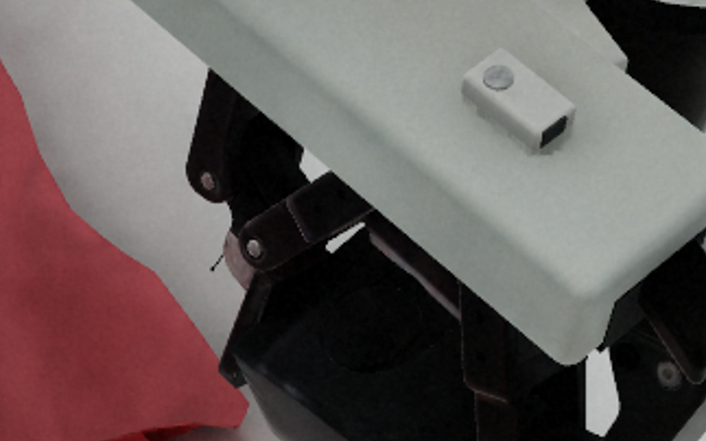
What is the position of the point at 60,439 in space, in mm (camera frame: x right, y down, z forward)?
(-82, 61, 626)

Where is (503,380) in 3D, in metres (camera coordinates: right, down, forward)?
(0.032, 0.034, 0.476)

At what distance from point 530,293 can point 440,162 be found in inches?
0.98

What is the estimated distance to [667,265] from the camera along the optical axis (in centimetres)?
35.0

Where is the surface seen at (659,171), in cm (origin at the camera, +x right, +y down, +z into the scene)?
(4.8, -0.8, 35.2)

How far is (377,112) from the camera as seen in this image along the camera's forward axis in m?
0.357

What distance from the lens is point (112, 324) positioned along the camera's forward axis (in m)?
0.652

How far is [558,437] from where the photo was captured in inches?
19.48

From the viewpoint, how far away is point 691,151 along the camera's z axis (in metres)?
0.354

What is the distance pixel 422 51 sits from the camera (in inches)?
14.34

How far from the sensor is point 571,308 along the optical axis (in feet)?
1.123

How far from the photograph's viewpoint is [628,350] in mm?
454

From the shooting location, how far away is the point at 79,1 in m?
0.743
